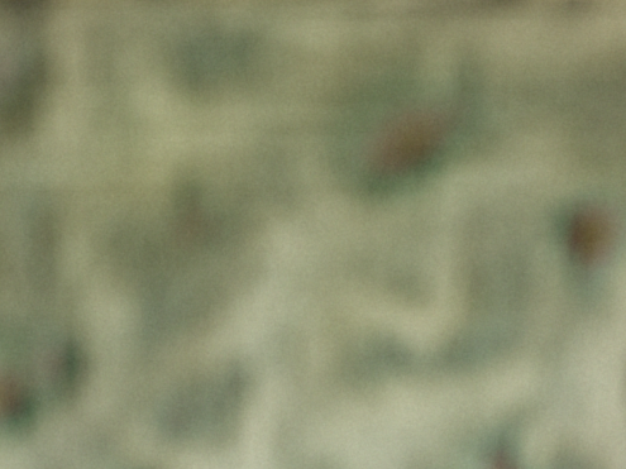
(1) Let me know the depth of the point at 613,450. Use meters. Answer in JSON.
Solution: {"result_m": 0.090}
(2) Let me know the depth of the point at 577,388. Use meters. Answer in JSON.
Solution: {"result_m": 0.088}
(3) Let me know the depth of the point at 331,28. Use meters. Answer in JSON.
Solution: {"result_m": 0.077}
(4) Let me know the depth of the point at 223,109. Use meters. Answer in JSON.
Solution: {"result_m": 0.079}
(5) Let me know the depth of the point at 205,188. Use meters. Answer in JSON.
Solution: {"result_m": 0.080}
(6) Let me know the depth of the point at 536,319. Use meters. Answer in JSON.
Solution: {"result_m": 0.086}
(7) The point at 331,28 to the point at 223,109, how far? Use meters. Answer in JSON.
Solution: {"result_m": 0.008}
